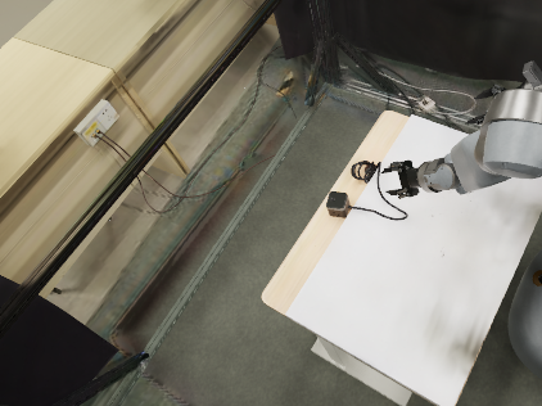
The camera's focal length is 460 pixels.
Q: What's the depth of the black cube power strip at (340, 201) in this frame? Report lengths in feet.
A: Close to 4.6ft.
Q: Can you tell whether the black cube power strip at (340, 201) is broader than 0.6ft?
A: No
